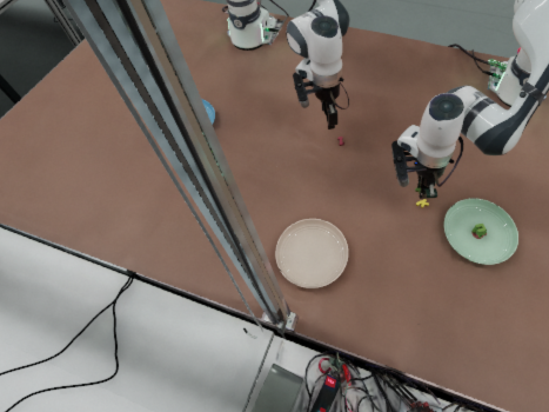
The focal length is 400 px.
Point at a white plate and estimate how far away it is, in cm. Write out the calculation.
Location: (316, 265)
Endpoints: (275, 253), (347, 253)
Apparent span = 347 − 275 = 72 px
True span ≈ 19.9 cm
Distance from the camera = focal length × true span / apparent span = 400 × 19.9 / 72 = 110.6 cm
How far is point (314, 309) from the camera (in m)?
1.024
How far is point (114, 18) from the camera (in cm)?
25.8
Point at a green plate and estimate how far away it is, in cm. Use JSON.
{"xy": [466, 216], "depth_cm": 115.6}
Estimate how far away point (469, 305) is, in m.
1.016
